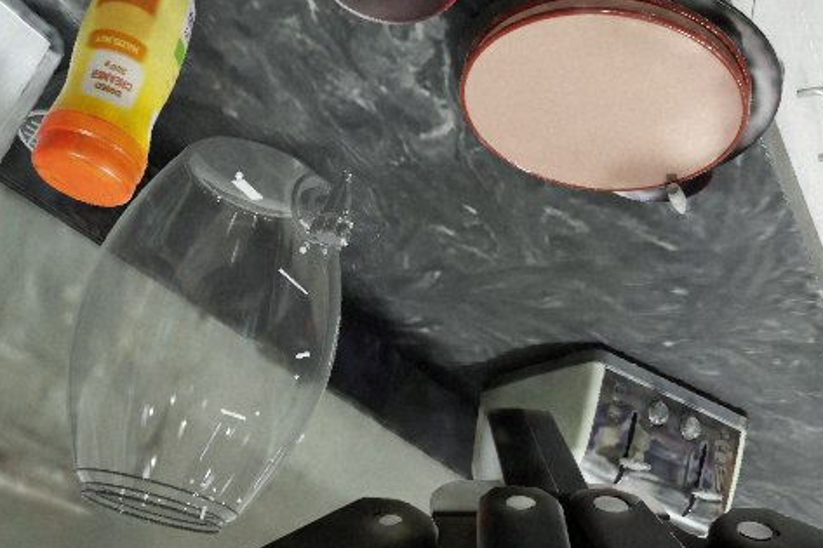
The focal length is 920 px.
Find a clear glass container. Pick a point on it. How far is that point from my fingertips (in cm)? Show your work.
Where the fingertips would meet: pixel (510, 456), depth ≈ 17.4 cm
Clear glass container: pixel (223, 383), depth ≈ 76.5 cm
Forward = object depth − fingertip depth = 76.5 − 17.4 = 59.1 cm
Right of the fingertips ≈ -16.0 cm
Down from the fingertips ≈ -2.6 cm
Straight-line distance = √(forward² + right² + down²) = √(59.1² + (-16.0)² + (-2.6)²) = 61.3 cm
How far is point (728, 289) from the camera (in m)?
0.93
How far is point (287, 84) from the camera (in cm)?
77.2
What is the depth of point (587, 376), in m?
1.11
